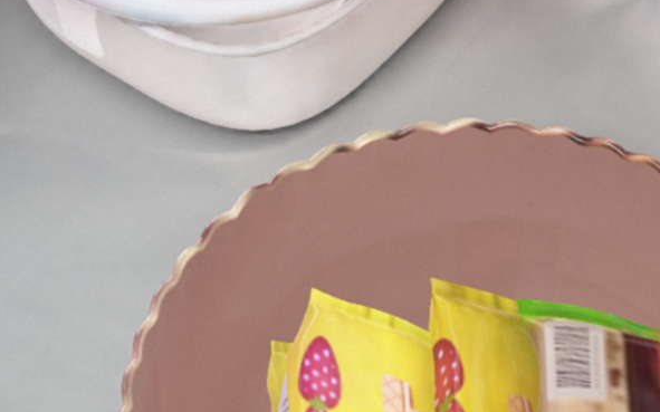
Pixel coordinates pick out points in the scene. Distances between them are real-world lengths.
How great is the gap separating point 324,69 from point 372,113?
0.122 feet

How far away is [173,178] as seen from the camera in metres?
0.883

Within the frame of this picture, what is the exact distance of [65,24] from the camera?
2.931ft

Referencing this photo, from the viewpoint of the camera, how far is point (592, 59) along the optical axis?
2.985 ft

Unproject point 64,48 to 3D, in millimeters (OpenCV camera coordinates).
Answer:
(-102, -60, 929)

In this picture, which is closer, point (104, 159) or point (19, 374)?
point (19, 374)

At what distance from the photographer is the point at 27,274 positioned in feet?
2.813

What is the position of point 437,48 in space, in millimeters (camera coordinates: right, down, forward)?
(41, -60, 918)

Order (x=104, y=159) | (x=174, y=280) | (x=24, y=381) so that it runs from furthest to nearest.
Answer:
(x=104, y=159) > (x=24, y=381) > (x=174, y=280)

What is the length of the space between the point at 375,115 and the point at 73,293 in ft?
0.436

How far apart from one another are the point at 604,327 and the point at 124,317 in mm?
175

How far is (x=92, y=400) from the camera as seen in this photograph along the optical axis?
2.692ft

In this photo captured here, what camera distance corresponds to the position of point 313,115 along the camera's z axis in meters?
0.891

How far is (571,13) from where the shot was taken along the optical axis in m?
0.926

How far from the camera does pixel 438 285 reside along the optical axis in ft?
2.565

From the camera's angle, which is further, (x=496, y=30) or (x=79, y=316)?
(x=496, y=30)

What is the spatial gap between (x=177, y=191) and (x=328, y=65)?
0.236 feet
